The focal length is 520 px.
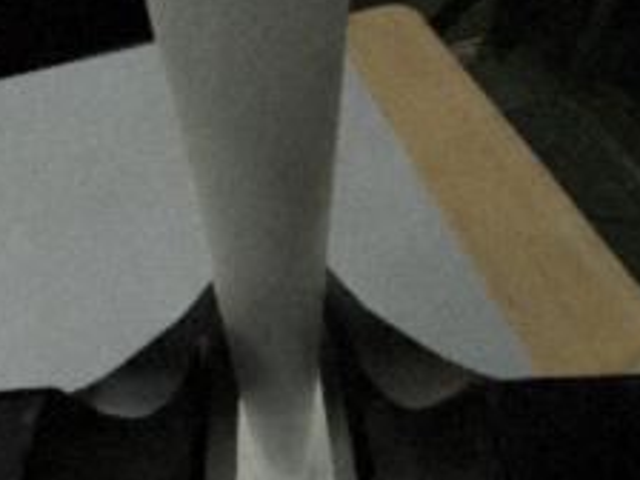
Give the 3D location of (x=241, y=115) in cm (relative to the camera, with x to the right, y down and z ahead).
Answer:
(-0.9, -1.3, 5.3)

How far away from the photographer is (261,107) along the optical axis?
2.07 inches

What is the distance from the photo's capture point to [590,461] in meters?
0.033

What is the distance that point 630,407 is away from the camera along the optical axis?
0.115ft

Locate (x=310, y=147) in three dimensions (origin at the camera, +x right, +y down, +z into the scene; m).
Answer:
(-0.002, -0.011, 0.061)

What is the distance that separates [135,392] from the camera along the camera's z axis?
0.072 metres

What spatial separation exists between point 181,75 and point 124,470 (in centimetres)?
3.9

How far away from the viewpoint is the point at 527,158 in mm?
415

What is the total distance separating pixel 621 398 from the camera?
0.116 feet

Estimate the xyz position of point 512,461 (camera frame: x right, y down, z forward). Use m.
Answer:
(0.011, 0.013, 0.033)

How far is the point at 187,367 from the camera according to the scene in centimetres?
8.4

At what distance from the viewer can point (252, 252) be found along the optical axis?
0.074 meters

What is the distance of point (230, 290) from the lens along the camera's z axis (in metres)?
0.086

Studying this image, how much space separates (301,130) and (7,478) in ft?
0.137

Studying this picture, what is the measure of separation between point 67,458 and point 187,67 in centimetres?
3.6
